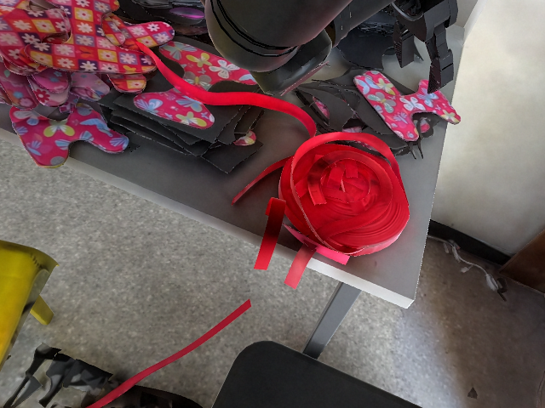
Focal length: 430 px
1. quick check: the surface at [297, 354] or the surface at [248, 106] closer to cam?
The surface at [248, 106]
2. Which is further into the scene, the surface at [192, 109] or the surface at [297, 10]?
The surface at [192, 109]
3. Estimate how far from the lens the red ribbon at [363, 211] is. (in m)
Approximately 0.605 m
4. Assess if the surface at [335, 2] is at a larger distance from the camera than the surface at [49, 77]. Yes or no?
No
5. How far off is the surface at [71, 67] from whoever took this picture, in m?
Approximately 0.630 m
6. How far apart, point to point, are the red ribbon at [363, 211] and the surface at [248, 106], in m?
Approximately 0.250 m
